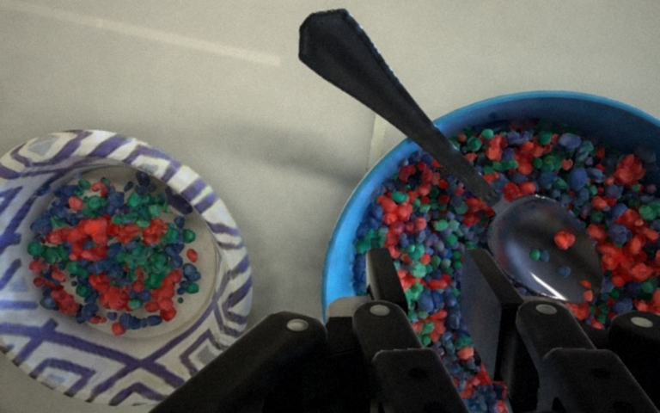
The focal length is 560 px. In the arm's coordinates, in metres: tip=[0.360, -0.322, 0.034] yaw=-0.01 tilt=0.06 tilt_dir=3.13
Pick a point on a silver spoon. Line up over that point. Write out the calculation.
Silver spoon: at (333, 57)
Spot straight below the gripper: (400, 200)
Error right in the image ≈ -0.029 m
Error up in the image ≈ 0.063 m
Image right, in the arm's axes = (cos(yaw), sin(yaw)) = (cos(-0.01), sin(-0.01)) = (1.000, -0.010)
Image up, in the arm's axes = (-sin(yaw), cos(yaw)) = (0.010, 1.000)
Move = error right * image right + error up * image up = -0.029 * (1.000, -0.010) + 0.063 * (0.010, 1.000) = (-0.028, 0.063) m
Goal = tip + move = (0.360, -0.322) + (-0.028, 0.063) = (0.332, -0.259) m
Distance to move = sqrt((-0.028)^2 + 0.063^2) = 0.069 m
Lined up to begin with (within 0.02 m)? 0.069 >= 0.02, so no
